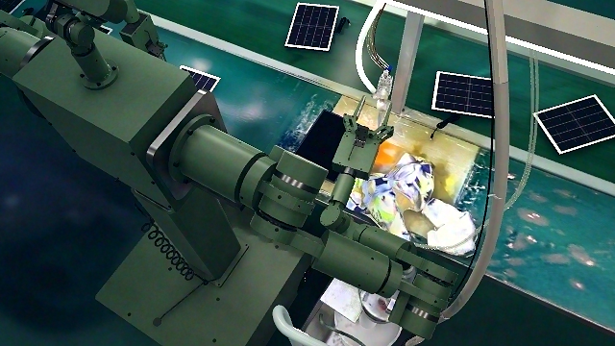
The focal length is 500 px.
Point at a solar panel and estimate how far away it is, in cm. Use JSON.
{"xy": [318, 25], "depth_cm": 171.0}
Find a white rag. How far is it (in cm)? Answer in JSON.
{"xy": [442, 219], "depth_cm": 132.1}
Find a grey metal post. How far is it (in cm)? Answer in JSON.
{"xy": [408, 44], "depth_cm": 126.6}
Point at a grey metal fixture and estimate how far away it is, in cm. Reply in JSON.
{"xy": [381, 106], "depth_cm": 136.5}
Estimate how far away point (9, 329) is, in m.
2.000
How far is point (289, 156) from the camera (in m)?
0.864
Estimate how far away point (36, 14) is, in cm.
182.1
